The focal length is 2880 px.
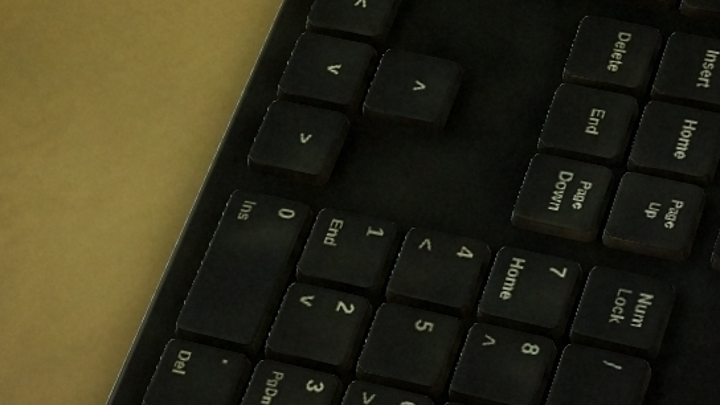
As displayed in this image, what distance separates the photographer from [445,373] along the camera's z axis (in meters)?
0.560

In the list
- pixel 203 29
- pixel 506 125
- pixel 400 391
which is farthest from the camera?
pixel 203 29

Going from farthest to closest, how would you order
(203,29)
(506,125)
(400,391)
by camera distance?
(203,29) > (506,125) > (400,391)

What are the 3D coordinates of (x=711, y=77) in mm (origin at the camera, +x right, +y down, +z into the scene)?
(73, -26, 597)

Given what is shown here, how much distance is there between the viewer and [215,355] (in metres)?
0.566

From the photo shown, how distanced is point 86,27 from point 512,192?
11.5 cm

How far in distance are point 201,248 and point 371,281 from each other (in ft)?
0.122

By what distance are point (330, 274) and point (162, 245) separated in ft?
0.166

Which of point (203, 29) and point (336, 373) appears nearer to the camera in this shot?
point (336, 373)

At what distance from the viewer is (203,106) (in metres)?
0.632

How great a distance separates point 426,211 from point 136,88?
0.275 ft

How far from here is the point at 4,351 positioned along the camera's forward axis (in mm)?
596

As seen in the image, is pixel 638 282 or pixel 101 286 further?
pixel 101 286

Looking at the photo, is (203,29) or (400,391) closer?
(400,391)

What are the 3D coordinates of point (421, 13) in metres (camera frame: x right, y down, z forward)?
(0.013, -0.040, 0.618)

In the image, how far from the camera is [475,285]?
1.875 ft

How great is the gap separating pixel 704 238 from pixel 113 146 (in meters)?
0.134

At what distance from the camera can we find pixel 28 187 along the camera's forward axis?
2.035ft

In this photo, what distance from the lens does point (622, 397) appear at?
55.2cm

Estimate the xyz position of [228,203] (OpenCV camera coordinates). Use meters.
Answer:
(-0.027, 0.000, 0.588)

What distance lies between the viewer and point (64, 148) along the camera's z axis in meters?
0.626

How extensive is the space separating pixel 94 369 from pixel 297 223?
5.3 centimetres

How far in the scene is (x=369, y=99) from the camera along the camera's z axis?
1.972 ft
